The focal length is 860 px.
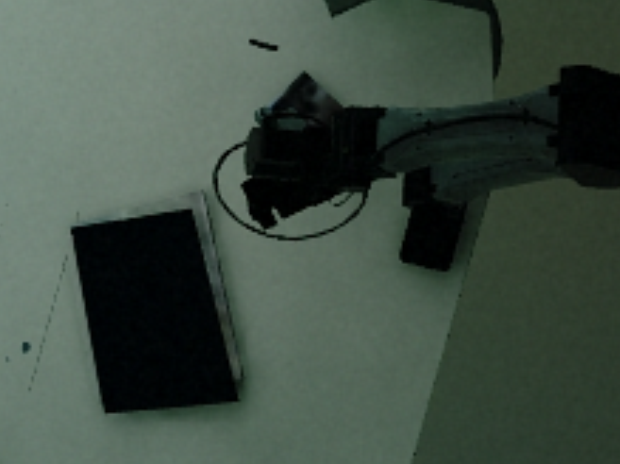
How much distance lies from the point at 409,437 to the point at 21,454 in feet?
1.888

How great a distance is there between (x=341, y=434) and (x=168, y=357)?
268 mm

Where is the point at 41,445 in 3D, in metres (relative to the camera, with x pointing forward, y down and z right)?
(1.236, 0.321, -0.403)

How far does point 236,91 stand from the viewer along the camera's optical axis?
1.289 metres

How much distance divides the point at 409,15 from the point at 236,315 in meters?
0.494

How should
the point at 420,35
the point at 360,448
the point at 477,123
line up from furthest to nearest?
1. the point at 420,35
2. the point at 360,448
3. the point at 477,123

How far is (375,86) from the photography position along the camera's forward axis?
4.153 feet

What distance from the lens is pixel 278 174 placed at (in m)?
0.985

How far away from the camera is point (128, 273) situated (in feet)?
4.071

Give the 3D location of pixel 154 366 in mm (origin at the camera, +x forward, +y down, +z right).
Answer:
(1215, 194, -224)

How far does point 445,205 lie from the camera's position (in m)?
1.097

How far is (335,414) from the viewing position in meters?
1.198

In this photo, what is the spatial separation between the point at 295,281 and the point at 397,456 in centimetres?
28.2

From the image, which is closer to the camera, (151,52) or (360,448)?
(360,448)

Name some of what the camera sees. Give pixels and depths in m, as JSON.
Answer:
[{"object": "laptop computer", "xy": [151, 352], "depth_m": 1.219}]

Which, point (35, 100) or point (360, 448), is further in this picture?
point (35, 100)

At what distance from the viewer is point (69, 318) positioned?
49.71 inches

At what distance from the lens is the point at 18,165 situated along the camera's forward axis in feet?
4.300
